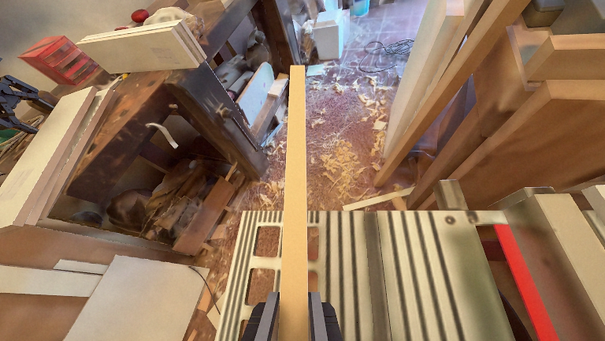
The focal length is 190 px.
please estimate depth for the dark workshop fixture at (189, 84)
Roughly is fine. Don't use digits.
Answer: sixty-six centimetres
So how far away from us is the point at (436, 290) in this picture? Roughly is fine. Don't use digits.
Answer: twenty-one centimetres
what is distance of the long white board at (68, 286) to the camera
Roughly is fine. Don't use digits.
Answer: seventy-two centimetres
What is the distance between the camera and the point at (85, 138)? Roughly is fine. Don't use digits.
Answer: fifty-four centimetres
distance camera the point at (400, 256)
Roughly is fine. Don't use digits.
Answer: twenty-three centimetres
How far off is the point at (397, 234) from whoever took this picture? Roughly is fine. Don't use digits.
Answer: twenty-five centimetres
